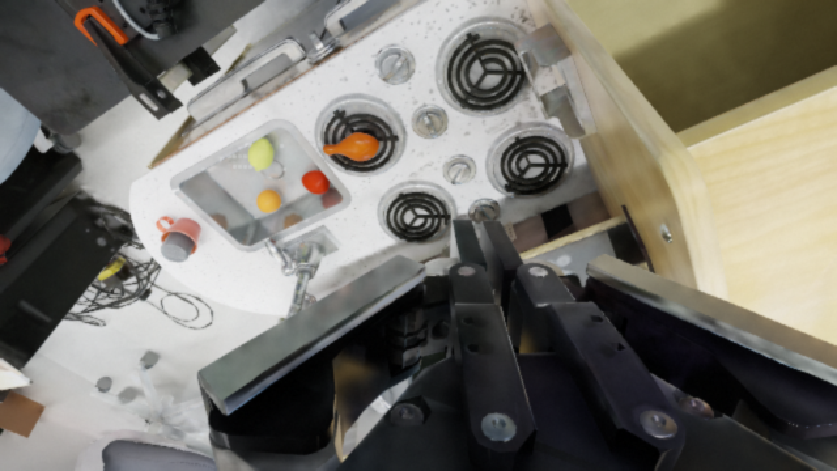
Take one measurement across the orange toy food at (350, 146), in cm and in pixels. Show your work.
True span ≈ 8.0 cm
Opposite edges: (323, 146), (378, 146)
Span in pixels = 378 - 323 = 55 px
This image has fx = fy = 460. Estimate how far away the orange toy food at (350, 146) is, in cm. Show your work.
Distance from the camera = focal length × true span / span in pixels = 460 × 8.0 / 55 = 66.9 cm
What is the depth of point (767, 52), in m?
0.41
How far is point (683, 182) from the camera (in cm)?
18.2
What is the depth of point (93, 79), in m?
0.47
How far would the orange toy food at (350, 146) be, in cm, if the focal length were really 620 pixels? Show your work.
Distance from the camera = focal length × true span / span in pixels = 620 × 8.0 / 55 = 90.2 cm
